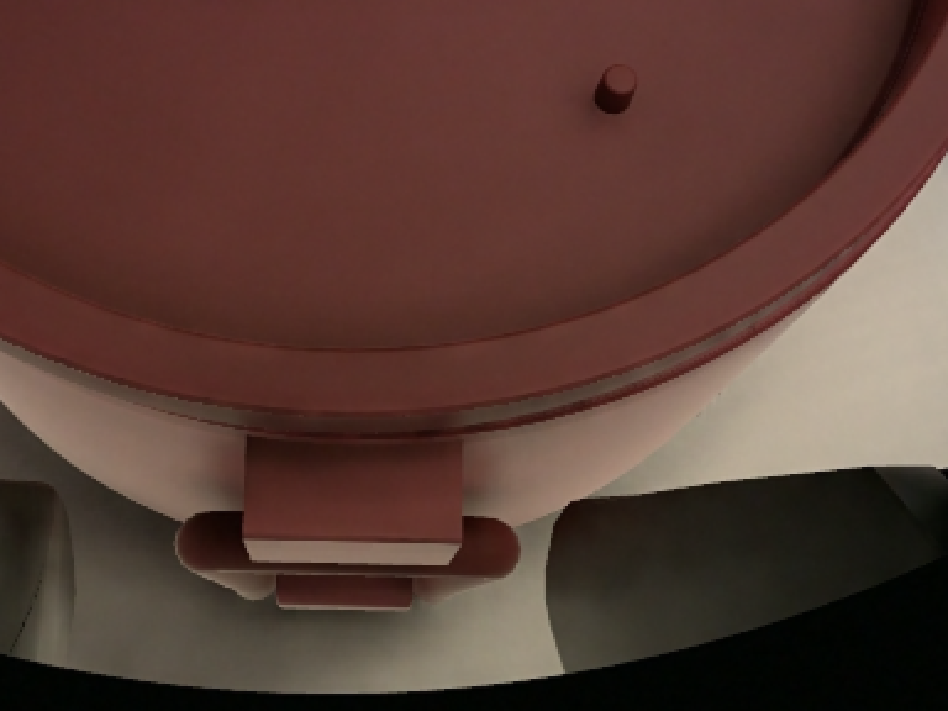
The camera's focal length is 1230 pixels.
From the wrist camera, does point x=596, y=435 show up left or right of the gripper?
right
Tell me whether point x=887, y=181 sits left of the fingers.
no
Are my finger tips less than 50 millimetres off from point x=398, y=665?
no
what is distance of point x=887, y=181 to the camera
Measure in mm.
115 millimetres
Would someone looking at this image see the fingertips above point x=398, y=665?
yes
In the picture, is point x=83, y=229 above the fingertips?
yes
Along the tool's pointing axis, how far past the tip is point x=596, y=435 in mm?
13 millimetres
